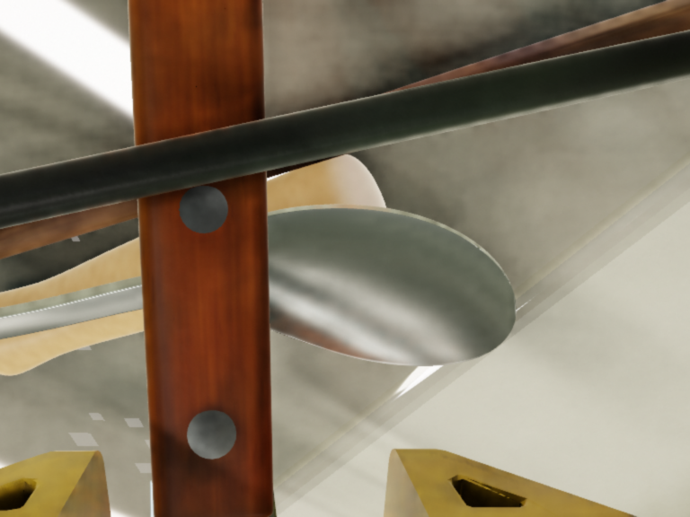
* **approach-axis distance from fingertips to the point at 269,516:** 0.7 cm
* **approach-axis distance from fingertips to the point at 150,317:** 1.6 cm
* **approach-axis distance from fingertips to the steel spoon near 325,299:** 5.7 cm
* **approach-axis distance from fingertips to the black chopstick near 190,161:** 1.8 cm
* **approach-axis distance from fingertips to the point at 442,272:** 4.6 cm
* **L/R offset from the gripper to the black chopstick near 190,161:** 0.6 cm left
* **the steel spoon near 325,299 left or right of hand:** Right
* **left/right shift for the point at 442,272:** 2.9 cm right
